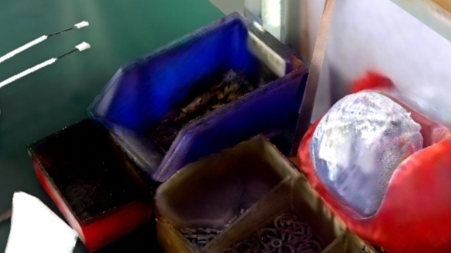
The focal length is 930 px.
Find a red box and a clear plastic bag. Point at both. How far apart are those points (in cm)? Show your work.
Red box: at (107, 232), depth ≈ 92.4 cm
Clear plastic bag: at (347, 169), depth ≈ 84.9 cm
Offset across the image ≈ 24.1 cm
Depth offset = 92.4 - 84.9 = 7.5 cm
Distance = sqrt(offset across the image^2 + depth offset^2) = sqrt(24.1^2 + 7.5^2) = 25.2 cm
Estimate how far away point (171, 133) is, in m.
1.025
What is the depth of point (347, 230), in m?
0.856
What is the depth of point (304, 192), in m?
0.910
